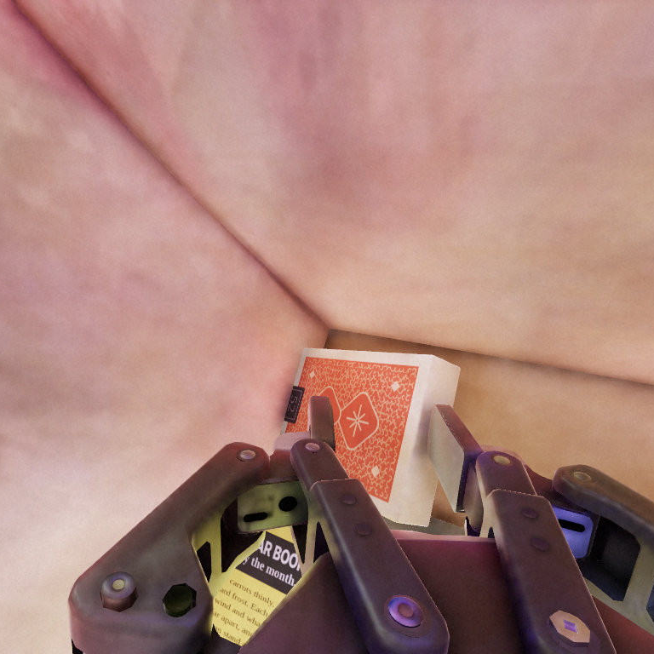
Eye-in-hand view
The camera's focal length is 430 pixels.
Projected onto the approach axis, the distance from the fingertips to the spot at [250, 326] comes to 3.7 cm.
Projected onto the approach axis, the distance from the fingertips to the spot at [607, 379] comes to 3.7 cm.
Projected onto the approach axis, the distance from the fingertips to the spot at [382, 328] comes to 7.7 cm.
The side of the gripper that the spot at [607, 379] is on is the right.
